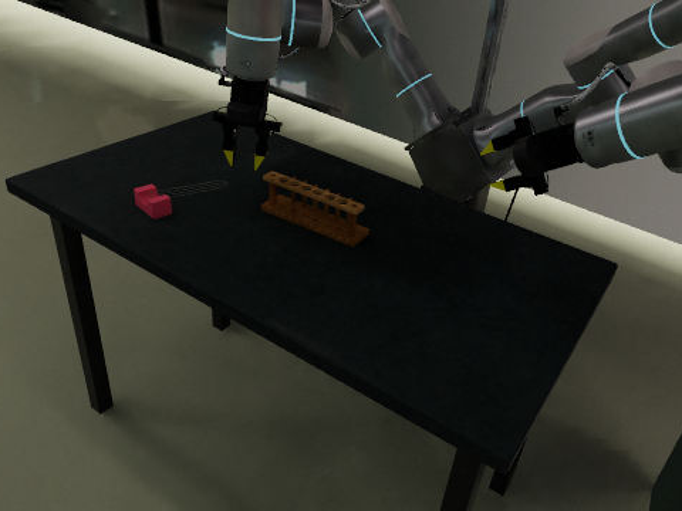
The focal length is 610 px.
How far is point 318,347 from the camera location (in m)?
1.01

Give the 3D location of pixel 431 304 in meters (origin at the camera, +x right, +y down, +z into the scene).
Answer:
(0.169, 0.092, 1.130)

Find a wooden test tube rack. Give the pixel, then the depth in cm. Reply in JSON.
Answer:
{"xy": [311, 222], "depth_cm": 131.8}

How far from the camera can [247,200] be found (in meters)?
1.40

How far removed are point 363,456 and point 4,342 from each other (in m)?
1.22

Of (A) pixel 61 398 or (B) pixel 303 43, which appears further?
(A) pixel 61 398

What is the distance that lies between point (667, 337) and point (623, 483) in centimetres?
80.8

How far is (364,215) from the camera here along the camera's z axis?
139.1 centimetres

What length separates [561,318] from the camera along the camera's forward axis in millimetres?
1123

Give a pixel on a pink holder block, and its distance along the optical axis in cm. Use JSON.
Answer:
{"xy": [152, 207], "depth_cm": 129.1}

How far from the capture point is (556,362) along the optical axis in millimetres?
1020

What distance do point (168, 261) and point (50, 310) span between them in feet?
4.00

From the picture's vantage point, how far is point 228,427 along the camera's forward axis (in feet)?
5.90

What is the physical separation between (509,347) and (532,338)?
5.4 cm

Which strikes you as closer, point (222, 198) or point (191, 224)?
point (191, 224)

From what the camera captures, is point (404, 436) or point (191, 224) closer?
point (191, 224)

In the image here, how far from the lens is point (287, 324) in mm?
1055

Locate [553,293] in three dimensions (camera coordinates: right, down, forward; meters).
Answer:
(0.424, 0.075, 1.190)

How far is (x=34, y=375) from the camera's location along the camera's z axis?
6.305ft
